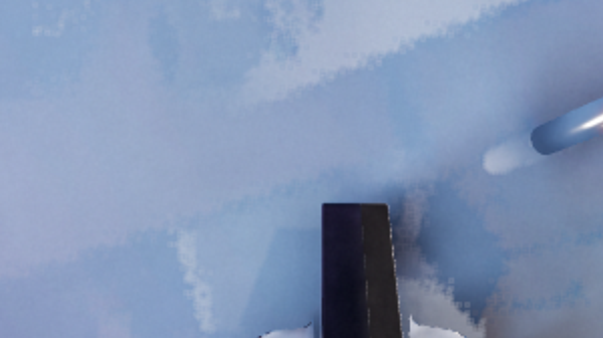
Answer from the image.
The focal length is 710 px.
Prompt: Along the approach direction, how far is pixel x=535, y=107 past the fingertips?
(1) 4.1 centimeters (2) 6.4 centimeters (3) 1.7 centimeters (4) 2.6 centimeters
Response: 1

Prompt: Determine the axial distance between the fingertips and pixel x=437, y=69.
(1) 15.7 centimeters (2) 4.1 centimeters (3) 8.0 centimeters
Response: 2

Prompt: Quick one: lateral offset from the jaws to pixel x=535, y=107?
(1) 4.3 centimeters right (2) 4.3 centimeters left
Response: 1

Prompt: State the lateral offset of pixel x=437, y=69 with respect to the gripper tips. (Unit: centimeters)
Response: 2.0 centimeters right

